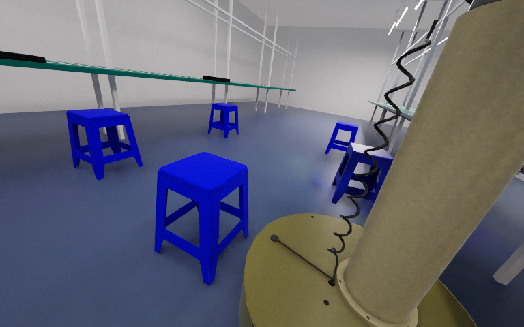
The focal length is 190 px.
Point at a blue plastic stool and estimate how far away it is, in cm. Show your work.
Position in the image: (211, 169)
Endpoints: (200, 264), (204, 151)
Size in pixels = sqrt((204 - 200)**2 + (264 - 151)**2) = 113 px
Physical size ~ 50.2 cm
Distance from the camera = focal length * physical size / size in pixels = 190 * 50.2 / 113 = 84.4 cm
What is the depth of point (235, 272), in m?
0.87
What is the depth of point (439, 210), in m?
0.31
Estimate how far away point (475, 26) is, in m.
0.26
